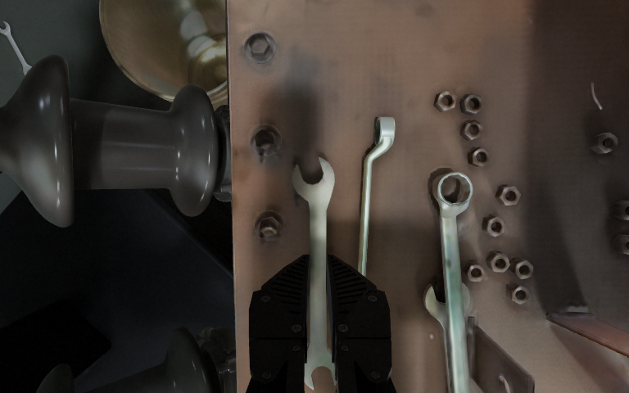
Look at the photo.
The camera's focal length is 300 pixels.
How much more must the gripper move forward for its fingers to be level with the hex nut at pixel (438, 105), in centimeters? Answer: 5.7 cm from the fingertips.
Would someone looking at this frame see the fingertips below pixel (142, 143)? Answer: Yes.
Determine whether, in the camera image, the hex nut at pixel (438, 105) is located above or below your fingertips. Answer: The hex nut at pixel (438, 105) appears above the fingertips in the camera image.
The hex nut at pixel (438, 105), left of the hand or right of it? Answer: Right, judging by the image.
